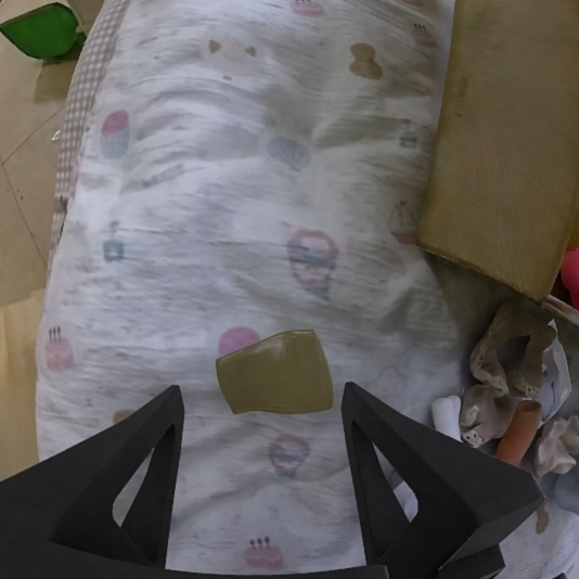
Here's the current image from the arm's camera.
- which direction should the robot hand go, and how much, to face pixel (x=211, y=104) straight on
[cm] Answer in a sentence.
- Depth aside, aligning with pixel (x=211, y=104) needs a move of 2.4 cm to the left and 11.2 cm up.
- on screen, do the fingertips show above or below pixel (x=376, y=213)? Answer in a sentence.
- In the image, the fingertips are below pixel (x=376, y=213).
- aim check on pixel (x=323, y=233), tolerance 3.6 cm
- no
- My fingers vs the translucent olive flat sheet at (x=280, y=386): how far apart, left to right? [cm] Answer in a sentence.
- Measured left/right from the fingertips, the translucent olive flat sheet at (x=280, y=386) sits 0.8 cm to the right.
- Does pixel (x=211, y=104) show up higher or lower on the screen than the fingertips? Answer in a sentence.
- Pixel (x=211, y=104) is higher in the picture.
